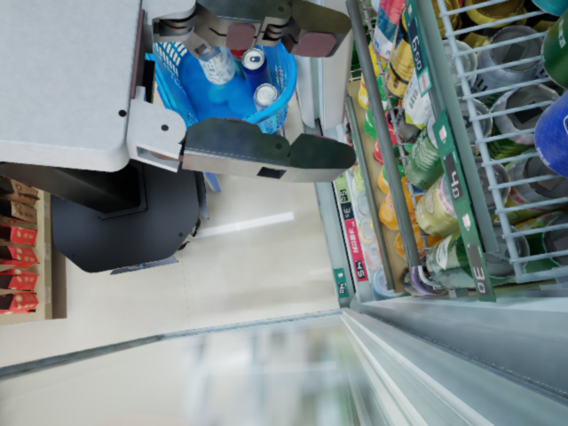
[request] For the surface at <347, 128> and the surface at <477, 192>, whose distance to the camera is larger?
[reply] The surface at <347, 128>.
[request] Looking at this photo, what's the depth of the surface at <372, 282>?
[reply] 1.065 m.
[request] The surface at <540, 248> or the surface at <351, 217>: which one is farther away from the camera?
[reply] The surface at <351, 217>.
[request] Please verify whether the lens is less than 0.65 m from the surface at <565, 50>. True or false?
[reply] True.
